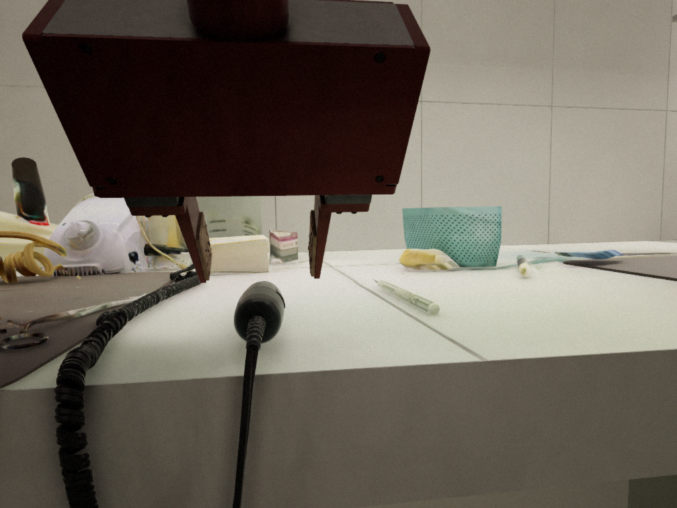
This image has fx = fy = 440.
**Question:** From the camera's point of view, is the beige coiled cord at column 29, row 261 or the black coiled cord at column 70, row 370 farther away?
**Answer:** The beige coiled cord

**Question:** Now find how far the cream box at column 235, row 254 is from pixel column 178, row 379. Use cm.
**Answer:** About 36.4 cm

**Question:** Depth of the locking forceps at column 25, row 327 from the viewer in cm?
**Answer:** About 26.5 cm

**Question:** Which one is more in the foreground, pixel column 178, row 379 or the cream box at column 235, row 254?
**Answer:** Pixel column 178, row 379

